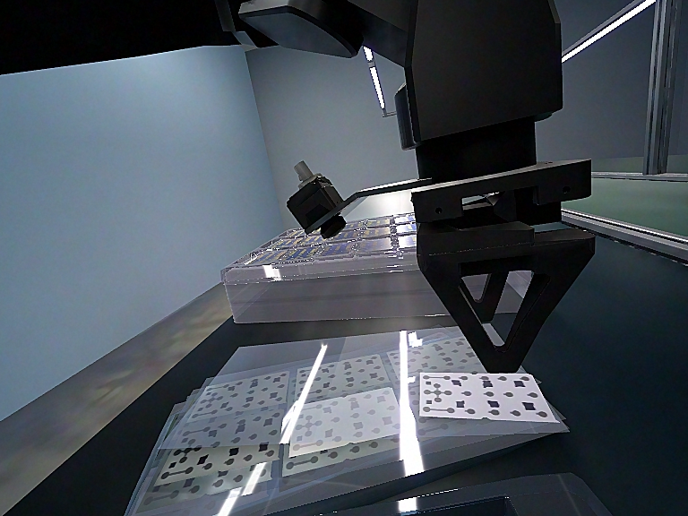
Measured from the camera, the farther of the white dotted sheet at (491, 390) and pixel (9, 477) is pixel (9, 477).
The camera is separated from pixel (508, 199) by 16 cm.
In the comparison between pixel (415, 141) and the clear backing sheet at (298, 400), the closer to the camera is pixel (415, 141).
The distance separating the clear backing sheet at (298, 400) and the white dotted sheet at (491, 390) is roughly 14 cm.
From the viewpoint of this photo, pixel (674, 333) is 26 cm away.
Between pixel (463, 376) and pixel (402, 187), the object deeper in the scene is pixel (463, 376).
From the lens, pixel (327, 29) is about 14 cm away.
